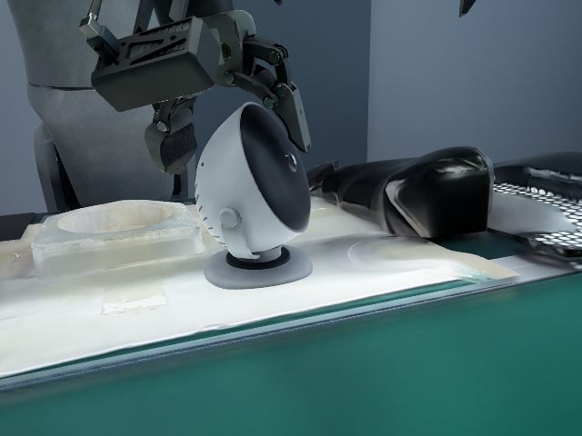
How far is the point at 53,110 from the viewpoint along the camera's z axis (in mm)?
659

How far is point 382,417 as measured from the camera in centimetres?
24.5

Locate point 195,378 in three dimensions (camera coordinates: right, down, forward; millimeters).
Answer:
(-56, 94, 279)

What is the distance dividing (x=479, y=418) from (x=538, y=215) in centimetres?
36.2

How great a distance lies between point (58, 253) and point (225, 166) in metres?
0.188

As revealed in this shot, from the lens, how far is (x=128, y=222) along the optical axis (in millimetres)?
555

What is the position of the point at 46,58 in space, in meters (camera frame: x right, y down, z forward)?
(-0.329, -0.215, 0.643)

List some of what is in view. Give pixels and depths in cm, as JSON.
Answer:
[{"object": "black bag", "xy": [423, 189], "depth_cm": 46.8}, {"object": "white translucent fixture", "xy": [59, 253], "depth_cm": 42.2}, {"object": "white dome", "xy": [269, 175], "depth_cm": 35.1}]

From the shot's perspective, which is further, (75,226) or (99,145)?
(99,145)

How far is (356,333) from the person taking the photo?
0.322 meters

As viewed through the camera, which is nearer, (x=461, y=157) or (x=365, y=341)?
(x=365, y=341)

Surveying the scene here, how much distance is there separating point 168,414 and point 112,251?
0.738 ft

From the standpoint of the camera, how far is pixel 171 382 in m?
0.275

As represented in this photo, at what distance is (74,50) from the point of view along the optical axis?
0.634 m

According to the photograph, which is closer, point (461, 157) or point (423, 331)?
point (423, 331)

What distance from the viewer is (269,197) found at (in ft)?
1.143

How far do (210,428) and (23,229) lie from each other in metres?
0.415

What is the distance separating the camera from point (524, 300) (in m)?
0.364
